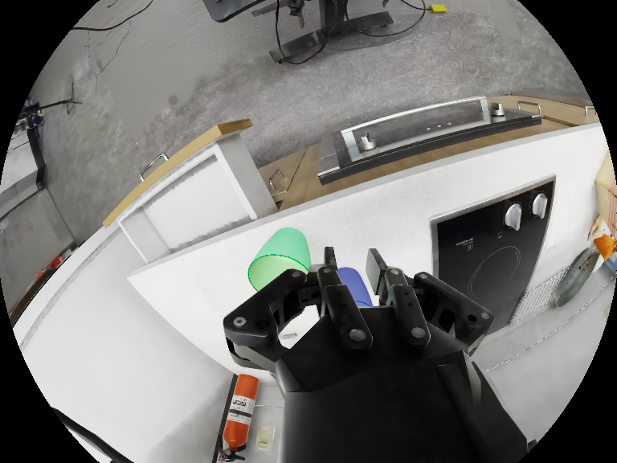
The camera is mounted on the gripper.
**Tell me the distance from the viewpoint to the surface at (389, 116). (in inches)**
about 17.7 in

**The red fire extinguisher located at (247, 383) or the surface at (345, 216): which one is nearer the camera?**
the surface at (345, 216)

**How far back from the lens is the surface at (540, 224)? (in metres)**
about 0.240 m

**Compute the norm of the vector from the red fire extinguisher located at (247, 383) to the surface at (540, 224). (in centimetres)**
about 95.3 cm

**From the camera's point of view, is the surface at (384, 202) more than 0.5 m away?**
no

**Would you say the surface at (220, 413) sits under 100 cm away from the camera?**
yes

